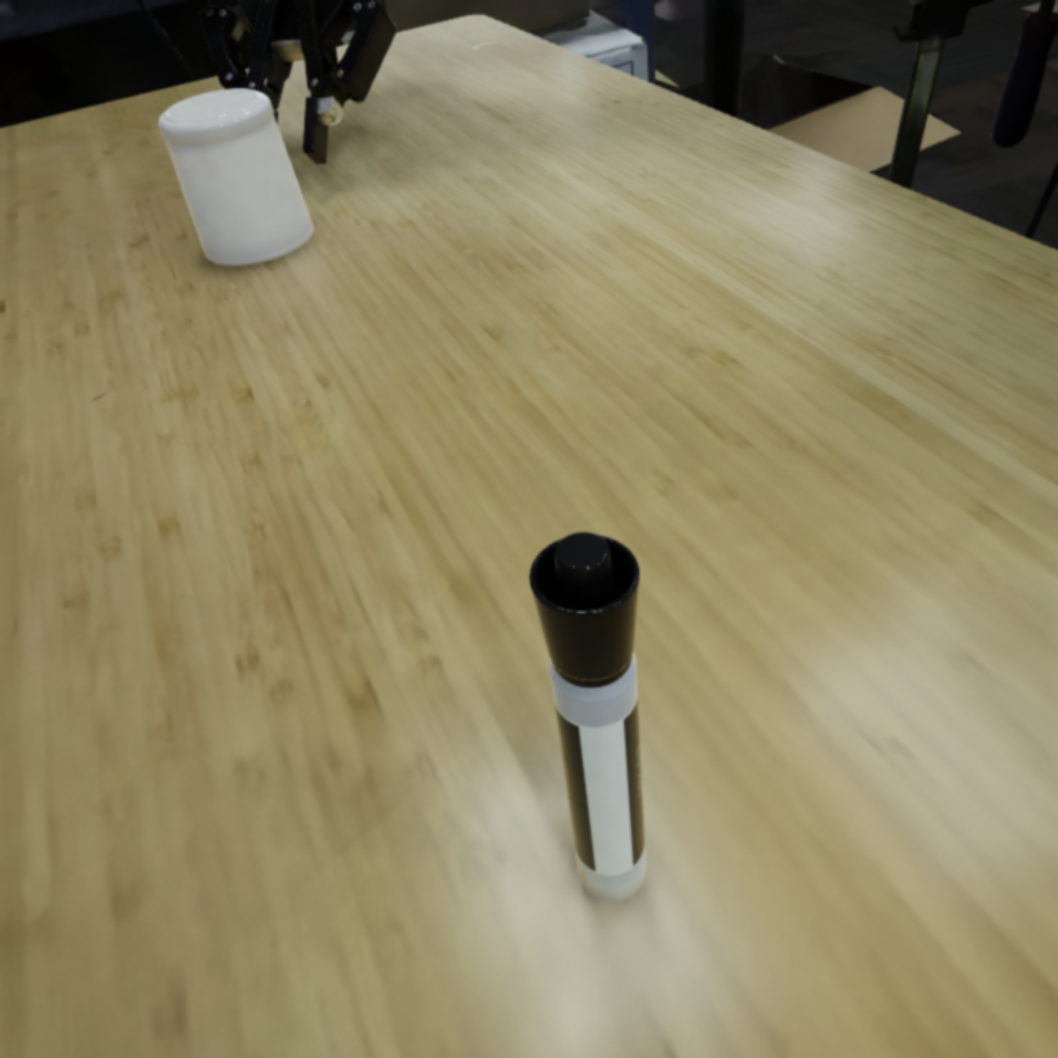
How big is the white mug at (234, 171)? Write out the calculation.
Actual size ~ 10.4 cm
Edge pixels: (207, 92), (265, 261)
Size in the image = sqrt((265 - 207)**2 + (261 - 92)**2) = 179 px
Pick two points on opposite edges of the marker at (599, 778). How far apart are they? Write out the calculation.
Actual size ~ 1.6 cm
Edge pixels: (566, 781), (641, 775)
Size in the image = sqrt((641 - 566)**2 + (781 - 775)**2) = 75 px
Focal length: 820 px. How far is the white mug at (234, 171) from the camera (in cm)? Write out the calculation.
Depth = focal length * actual size / size in the image = 820 * 10.4 / 179 = 47.6 cm
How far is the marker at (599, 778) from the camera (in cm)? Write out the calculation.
Depth = focal length * actual size / size in the image = 820 * 1.6 / 75 = 17.5 cm
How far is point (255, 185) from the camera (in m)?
0.488
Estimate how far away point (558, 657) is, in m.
0.144
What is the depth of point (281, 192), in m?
0.502
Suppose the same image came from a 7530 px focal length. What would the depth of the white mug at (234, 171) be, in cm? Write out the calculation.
Depth = focal length * actual size / size in the image = 7530 * 10.4 / 179 = 437.5 cm
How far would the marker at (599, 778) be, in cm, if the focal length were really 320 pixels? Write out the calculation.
Depth = focal length * actual size / size in the image = 320 * 1.6 / 75 = 6.8 cm
